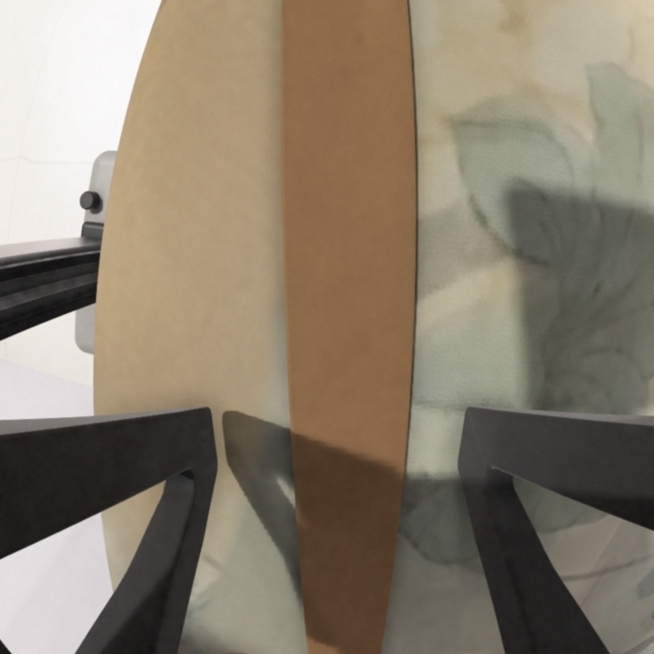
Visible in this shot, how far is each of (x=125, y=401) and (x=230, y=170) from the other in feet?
0.180

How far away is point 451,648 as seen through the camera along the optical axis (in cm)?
10.5

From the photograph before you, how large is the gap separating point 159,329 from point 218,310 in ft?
0.045

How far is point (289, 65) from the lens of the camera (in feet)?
0.212

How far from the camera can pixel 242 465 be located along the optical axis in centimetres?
8.6

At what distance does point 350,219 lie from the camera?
7.1 centimetres

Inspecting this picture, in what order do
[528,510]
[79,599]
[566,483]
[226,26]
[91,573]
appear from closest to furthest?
[566,483], [226,26], [528,510], [79,599], [91,573]

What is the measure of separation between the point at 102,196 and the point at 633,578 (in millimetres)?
945

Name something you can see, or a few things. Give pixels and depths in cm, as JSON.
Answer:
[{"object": "brown wooden ruler", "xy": [365, 131], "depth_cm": 6.8}]

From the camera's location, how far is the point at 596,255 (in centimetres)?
7.4

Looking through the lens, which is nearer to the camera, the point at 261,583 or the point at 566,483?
the point at 566,483

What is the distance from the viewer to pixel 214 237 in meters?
0.074

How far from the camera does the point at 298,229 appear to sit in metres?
0.072

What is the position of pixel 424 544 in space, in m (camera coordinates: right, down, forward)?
(0.026, 0.056, 0.091)

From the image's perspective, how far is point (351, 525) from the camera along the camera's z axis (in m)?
0.087

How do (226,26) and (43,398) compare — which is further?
(43,398)

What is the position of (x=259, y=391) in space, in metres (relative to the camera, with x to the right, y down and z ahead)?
(-0.014, 0.013, 0.081)

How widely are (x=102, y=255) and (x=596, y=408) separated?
121 mm
